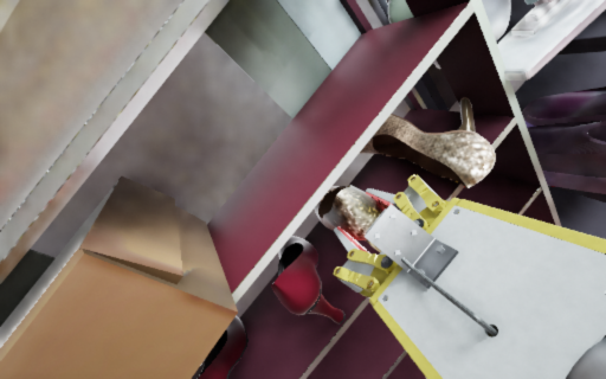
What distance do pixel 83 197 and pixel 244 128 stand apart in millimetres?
257

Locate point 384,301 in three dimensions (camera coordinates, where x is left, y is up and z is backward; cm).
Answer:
(-5.1, -7.1, -16.7)

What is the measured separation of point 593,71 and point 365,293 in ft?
2.255

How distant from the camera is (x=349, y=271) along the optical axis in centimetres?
22.3

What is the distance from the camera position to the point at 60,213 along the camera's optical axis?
382 mm

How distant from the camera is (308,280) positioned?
30.0 centimetres

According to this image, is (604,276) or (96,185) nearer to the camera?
(604,276)

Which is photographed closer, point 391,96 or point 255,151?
point 391,96

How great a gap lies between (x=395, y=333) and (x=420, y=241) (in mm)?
55

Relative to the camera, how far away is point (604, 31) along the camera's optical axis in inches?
10.10

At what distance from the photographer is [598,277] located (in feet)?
0.319

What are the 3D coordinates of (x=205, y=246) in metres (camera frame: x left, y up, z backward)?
(0.116, -0.068, -0.313)

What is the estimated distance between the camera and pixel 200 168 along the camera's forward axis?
1.439ft

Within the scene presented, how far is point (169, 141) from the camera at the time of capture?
1.335ft

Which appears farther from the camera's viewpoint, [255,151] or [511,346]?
[255,151]

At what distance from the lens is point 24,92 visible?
0.126 metres

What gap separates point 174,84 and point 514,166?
537 millimetres
